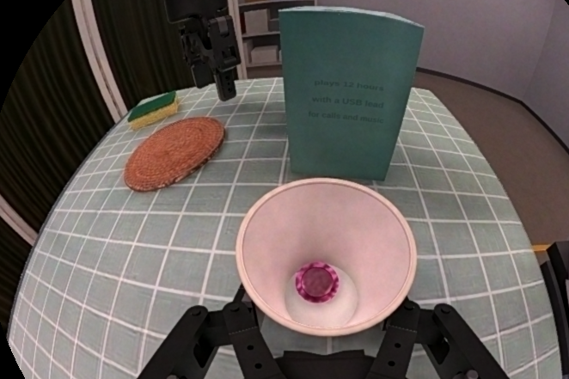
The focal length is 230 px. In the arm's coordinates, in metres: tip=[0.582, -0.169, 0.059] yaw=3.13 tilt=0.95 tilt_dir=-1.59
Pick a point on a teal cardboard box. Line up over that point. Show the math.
Teal cardboard box: at (346, 107)
Where the gripper would land: (319, 284)
Gap right in the image: about 0.022 m
Gap up in the image: about 0.116 m
Image right, in the arm's axes = (cos(yaw), sin(yaw)) = (cos(3.13), sin(3.13)) = (-1.000, 0.012)
Image up, in the arm's axes = (-sin(yaw), cos(yaw)) = (-0.012, -1.000)
Move = gap right * image right + gap up * image up = 0.022 * (-1.000, 0.012) + 0.116 * (-0.012, -1.000) = (-0.023, -0.116) m
New position = tip + move = (0.582, -0.169) + (-0.023, -0.116) = (0.559, -0.285) m
Distance to move = sqrt((-0.023)^2 + (-0.116)^2) = 0.118 m
Lined up before the move (within 0.02 m)? 0.118 >= 0.02, so no
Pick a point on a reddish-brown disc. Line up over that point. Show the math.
Reddish-brown disc: at (163, 159)
Where the gripper would land: (319, 284)
Gap right in the image: about -0.196 m
Gap up in the image: about 0.150 m
Image right, in the arm's axes = (cos(yaw), sin(yaw)) = (cos(3.13), sin(3.13)) = (-1.000, 0.012)
Image up, in the arm's axes = (-sin(yaw), cos(yaw)) = (-0.012, -1.000)
Move = gap right * image right + gap up * image up = -0.196 * (-1.000, 0.012) + 0.150 * (-0.012, -1.000) = (0.194, -0.152) m
New position = tip + move = (0.582, -0.169) + (0.194, -0.152) = (0.776, -0.321) m
Distance to move = sqrt(0.194^2 + (-0.152)^2) = 0.246 m
Lined up before the move (within 0.02 m)? 0.246 >= 0.02, so no
